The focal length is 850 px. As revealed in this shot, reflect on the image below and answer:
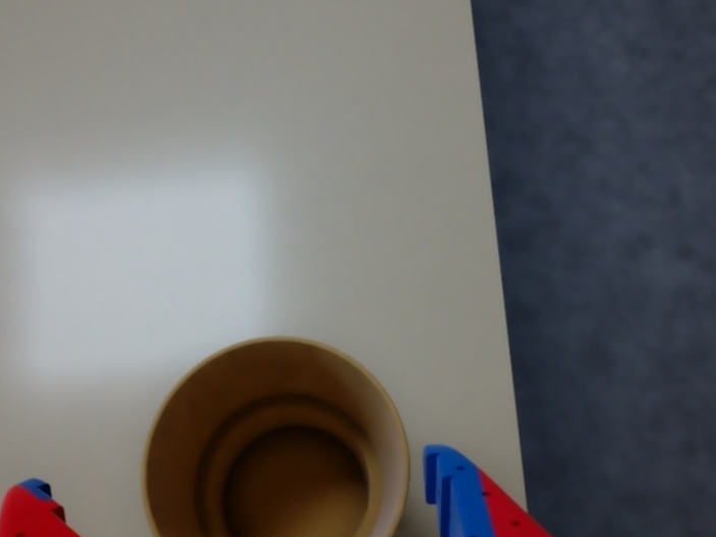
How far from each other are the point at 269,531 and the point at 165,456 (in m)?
0.06

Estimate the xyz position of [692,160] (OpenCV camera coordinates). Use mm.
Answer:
(436, -141, 1108)

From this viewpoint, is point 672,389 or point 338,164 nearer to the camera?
point 338,164

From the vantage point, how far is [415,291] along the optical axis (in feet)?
0.84

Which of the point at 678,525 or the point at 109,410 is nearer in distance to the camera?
the point at 109,410

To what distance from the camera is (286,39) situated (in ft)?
0.95

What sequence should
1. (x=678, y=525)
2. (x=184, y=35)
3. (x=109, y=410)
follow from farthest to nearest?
(x=678, y=525) → (x=184, y=35) → (x=109, y=410)

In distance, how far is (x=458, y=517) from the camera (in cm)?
14.6

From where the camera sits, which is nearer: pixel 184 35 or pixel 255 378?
pixel 255 378

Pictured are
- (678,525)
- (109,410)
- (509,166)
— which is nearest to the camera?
(109,410)

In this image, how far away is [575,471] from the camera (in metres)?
0.97

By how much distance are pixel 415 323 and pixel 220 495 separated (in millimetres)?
74

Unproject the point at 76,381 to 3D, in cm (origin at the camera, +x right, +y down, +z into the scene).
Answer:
(-8.2, 3.3, 24.7)

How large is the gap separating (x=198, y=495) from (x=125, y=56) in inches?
6.09

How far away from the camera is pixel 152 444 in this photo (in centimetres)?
17.5

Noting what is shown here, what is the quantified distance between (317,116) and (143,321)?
0.09 m

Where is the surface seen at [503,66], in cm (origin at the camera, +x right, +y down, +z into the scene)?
(19.8, -27.4, 115.6)

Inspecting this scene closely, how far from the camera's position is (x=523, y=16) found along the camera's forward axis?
118.6cm

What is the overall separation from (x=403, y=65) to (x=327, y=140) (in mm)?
38

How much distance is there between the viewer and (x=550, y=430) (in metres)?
0.98

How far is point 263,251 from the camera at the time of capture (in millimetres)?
262

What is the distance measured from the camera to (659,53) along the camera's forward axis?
1.17m

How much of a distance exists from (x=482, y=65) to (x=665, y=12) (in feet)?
0.91
